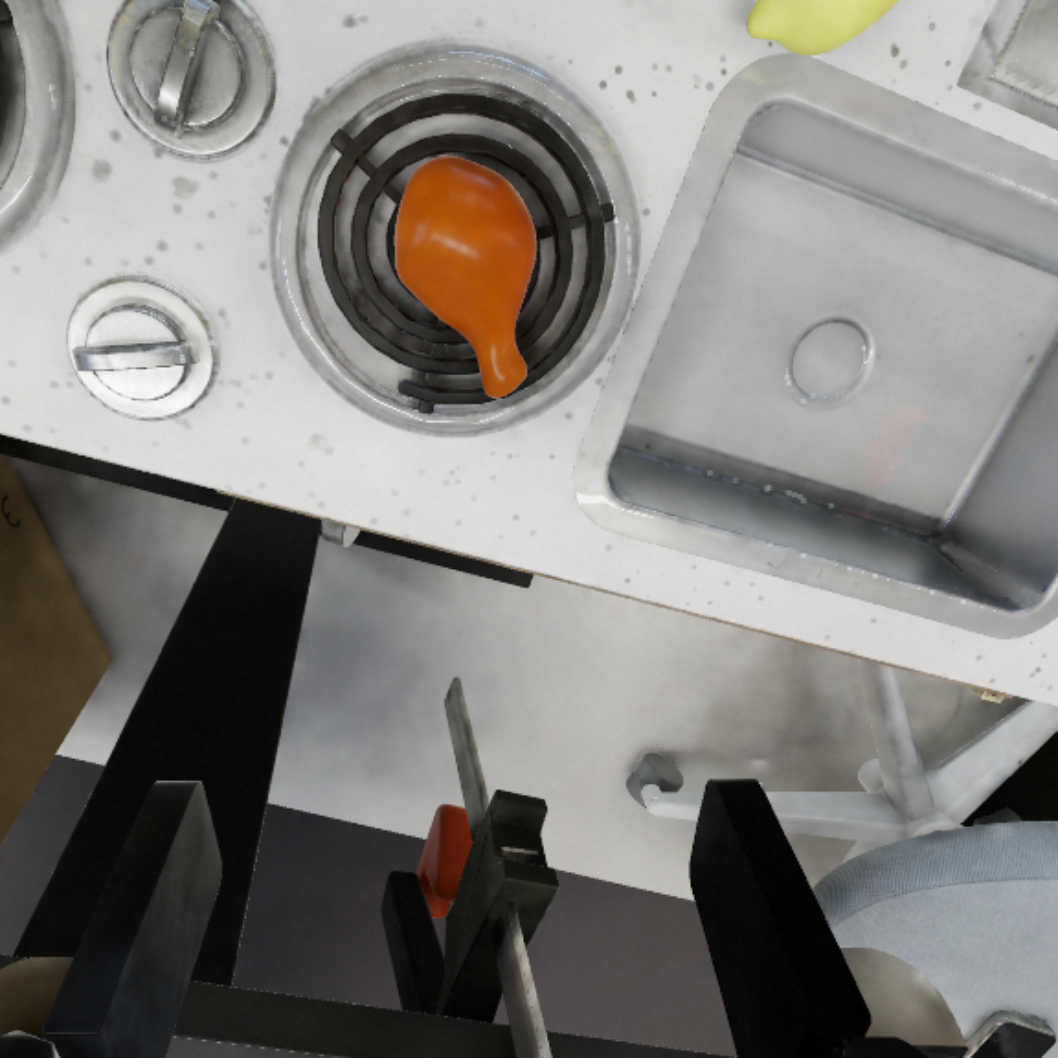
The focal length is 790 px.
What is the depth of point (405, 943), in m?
0.377
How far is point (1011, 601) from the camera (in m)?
0.380
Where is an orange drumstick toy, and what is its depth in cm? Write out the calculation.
Pixel: (476, 221)
Opposite edges: (398, 277), (530, 277)
Span in the image = 530 − 398 = 132 px
Real span ≈ 4.3 cm
Depth = focal length × real span / span in the image = 790 × 4.3 / 132 = 25.7 cm
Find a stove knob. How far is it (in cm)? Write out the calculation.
Pixel: (147, 344)
Opposite edges: (111, 390), (164, 314)
Span in the image = √((164 − 111)² + (390 − 314)²) = 93 px
Real span ≈ 3.4 cm
Depth = focal length × real span / span in the image = 790 × 3.4 / 93 = 28.9 cm
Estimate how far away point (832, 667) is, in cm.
106.7
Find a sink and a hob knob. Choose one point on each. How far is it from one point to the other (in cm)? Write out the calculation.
Sink: pixel (875, 421), depth ≈ 40.5 cm
Hob knob: pixel (175, 81), depth ≈ 24.6 cm
Difference in the image plane ≈ 31.1 cm
Depth difference = 40.5 − 24.6 = 15.9 cm
Total distance = √(difference in the image plane² + depth difference²) = √(31.1² + 15.9²) = 34.9 cm
